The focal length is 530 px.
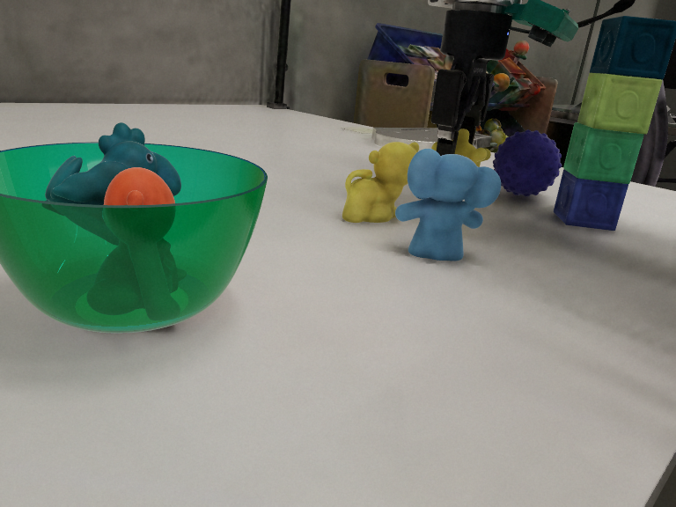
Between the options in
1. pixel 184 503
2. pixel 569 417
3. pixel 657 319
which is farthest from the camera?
pixel 657 319

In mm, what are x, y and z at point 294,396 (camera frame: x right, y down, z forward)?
(-21, 68, 249)

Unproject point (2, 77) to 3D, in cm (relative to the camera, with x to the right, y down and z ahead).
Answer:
(-66.3, -34.8, 104.0)

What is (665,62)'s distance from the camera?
1.684ft

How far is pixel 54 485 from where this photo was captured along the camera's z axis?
0.615ft

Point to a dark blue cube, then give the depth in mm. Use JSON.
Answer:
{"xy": [620, 46], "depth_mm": 512}

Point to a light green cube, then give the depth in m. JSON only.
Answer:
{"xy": [626, 99], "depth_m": 0.527}

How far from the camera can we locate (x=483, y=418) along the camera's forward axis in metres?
0.247

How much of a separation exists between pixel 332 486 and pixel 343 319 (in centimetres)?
13.5

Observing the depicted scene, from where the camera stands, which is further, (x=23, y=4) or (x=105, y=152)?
(x=23, y=4)

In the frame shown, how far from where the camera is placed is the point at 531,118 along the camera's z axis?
2.161 metres

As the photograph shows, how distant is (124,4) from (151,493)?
48.17 inches

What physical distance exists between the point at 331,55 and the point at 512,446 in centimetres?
172.1

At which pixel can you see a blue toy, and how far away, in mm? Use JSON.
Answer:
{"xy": [447, 176], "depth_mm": 411}

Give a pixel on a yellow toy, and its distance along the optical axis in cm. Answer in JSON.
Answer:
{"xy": [392, 172], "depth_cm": 50.8}

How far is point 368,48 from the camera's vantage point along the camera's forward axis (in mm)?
1892

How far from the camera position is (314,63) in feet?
5.689

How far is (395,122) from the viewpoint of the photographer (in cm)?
162.2

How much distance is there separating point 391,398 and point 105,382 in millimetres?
135

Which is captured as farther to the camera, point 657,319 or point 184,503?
point 657,319

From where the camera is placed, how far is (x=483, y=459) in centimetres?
22.1

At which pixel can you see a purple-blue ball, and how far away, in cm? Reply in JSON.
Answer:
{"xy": [536, 163], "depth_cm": 65.1}
